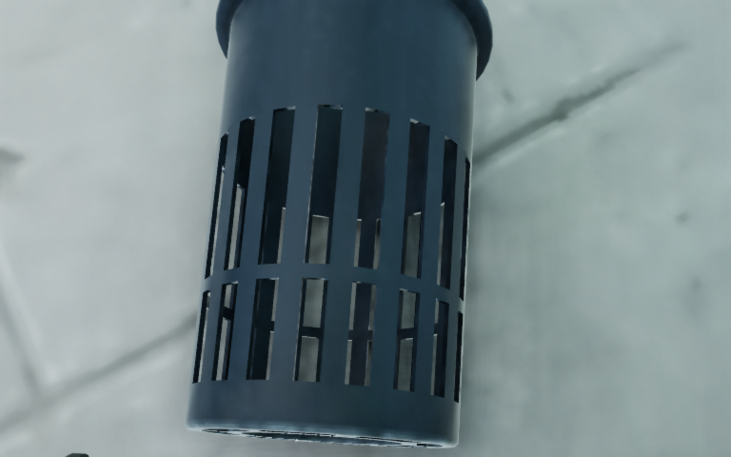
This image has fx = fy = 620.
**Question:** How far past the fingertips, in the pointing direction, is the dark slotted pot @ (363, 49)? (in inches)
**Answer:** Roughly 2.3 inches ahead of the tips.

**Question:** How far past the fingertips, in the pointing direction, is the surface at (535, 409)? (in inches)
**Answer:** Roughly 2.4 inches ahead of the tips.

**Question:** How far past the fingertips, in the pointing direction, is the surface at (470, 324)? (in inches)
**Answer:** Roughly 3.0 inches ahead of the tips.

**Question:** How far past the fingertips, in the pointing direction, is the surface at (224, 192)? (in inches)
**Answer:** Roughly 1.9 inches ahead of the tips.

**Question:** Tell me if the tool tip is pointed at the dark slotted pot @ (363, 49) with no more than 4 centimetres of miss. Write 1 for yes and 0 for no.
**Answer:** 0

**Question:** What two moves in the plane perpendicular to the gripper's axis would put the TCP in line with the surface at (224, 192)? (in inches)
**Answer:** Move 1.1 inches to the left and 1.6 inches up.

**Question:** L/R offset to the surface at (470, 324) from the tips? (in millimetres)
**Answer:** Should be 35 millimetres to the right.

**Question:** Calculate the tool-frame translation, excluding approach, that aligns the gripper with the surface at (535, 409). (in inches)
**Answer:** The sideways and vertical offset from the gripper's axis to the surface at (535, 409) is 2.0 inches to the right and 1.1 inches down.

